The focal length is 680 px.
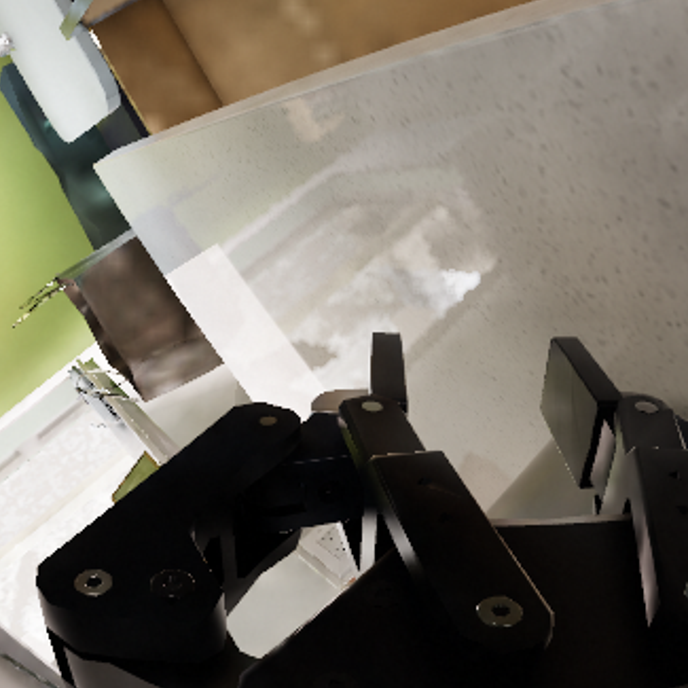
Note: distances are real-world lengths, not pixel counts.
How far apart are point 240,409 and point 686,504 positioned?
7.6cm

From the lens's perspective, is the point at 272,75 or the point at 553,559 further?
the point at 272,75

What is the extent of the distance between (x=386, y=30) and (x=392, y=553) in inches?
19.39

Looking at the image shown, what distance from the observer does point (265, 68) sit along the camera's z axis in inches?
26.69

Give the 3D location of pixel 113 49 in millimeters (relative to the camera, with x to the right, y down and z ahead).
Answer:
(-282, -341, 729)

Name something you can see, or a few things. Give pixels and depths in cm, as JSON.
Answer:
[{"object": "dark brown bag", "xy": [178, 356], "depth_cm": 109.2}]

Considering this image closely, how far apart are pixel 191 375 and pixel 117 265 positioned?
0.241 meters

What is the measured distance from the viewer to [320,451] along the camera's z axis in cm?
12.0

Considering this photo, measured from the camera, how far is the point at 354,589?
8.5 cm

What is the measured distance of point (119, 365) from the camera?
50.50 inches

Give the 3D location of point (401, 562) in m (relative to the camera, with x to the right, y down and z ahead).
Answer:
(0.007, 0.030, 0.090)

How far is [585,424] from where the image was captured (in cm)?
13.9

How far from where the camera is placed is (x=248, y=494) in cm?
12.0

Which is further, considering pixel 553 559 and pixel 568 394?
pixel 568 394

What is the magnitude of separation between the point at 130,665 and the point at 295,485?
1.95 inches

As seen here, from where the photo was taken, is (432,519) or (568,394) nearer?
(432,519)

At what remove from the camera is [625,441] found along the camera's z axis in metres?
0.113

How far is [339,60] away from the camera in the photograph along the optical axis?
572 mm
